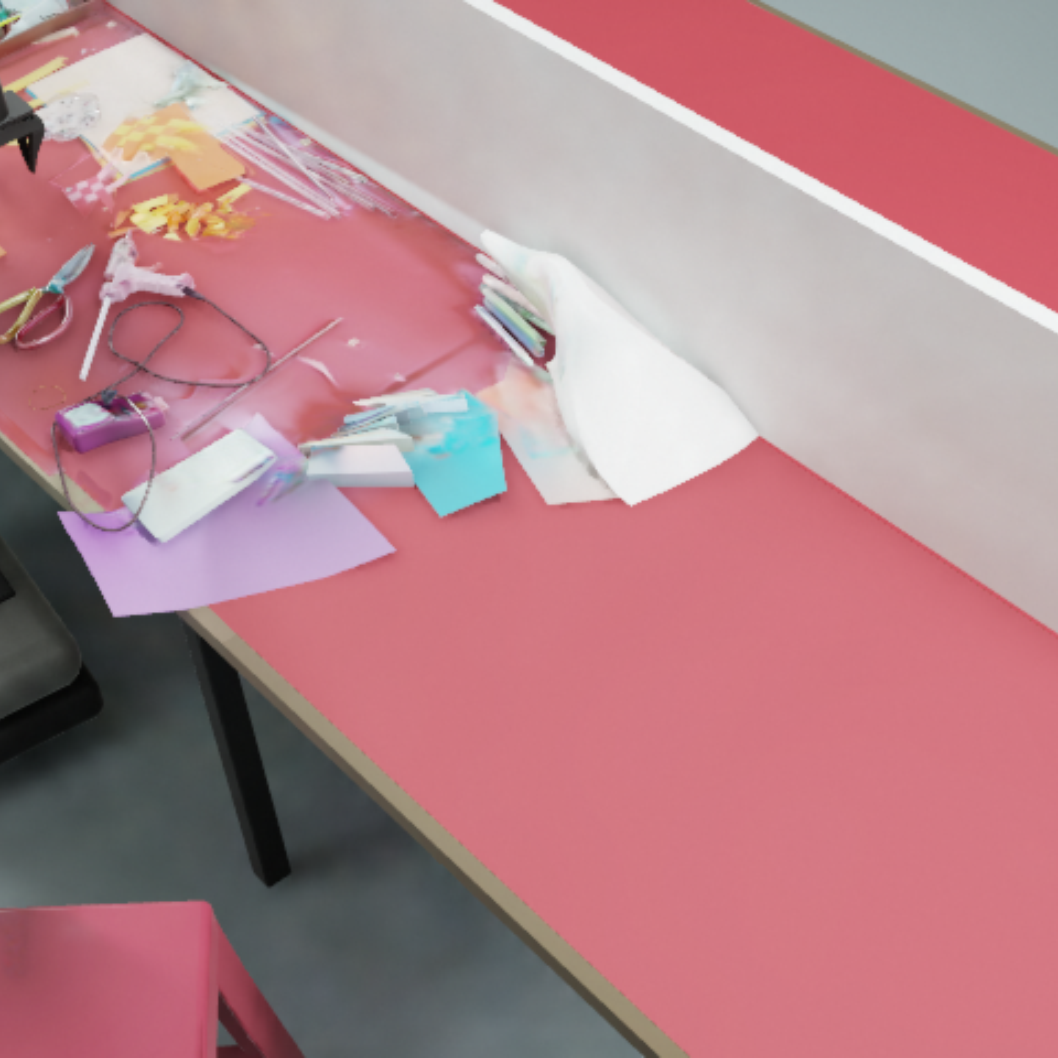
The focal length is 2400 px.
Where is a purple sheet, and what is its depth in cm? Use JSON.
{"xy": [272, 527], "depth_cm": 257.7}
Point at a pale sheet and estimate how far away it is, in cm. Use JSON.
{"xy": [514, 404], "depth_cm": 266.7}
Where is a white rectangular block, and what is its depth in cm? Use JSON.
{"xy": [212, 483], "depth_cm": 262.0}
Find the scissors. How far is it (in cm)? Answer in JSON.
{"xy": [78, 258], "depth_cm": 297.3}
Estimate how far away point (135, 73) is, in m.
3.287
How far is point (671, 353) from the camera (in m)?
2.589
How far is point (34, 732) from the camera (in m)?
3.311
